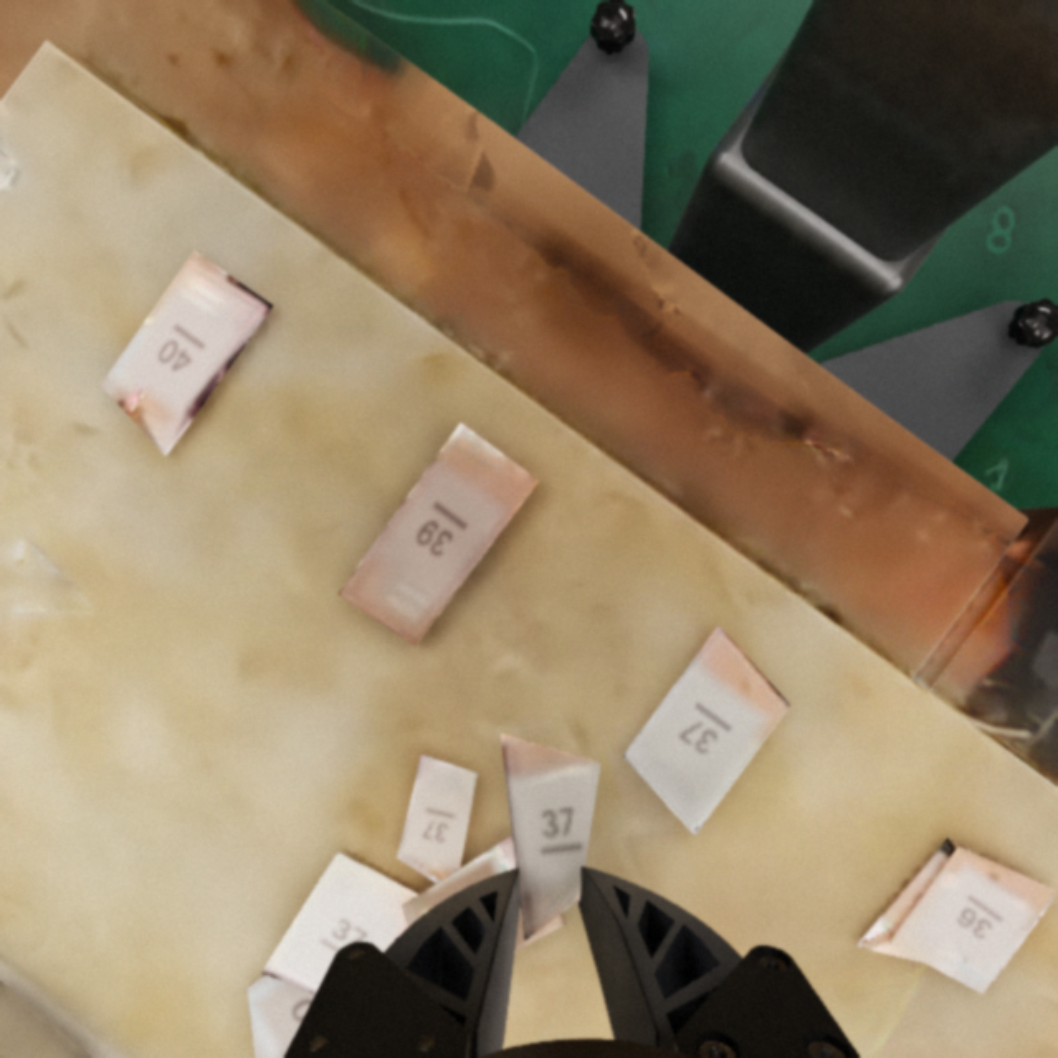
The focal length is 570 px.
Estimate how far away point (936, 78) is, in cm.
19.4
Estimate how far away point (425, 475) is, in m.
0.187
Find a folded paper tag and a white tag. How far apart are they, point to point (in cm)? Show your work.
Folded paper tag: pixel (971, 896), depth ~ 18.4 cm
White tag: pixel (544, 782), depth ~ 15.7 cm
Offset in the image plane ~ 14.6 cm
Depth offset = 18.4 - 15.7 = 2.7 cm
Straight-line distance = sqrt(offset in the image plane**2 + depth offset**2) = sqrt(14.6**2 + 2.7**2) = 14.8 cm
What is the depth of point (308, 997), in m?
0.189
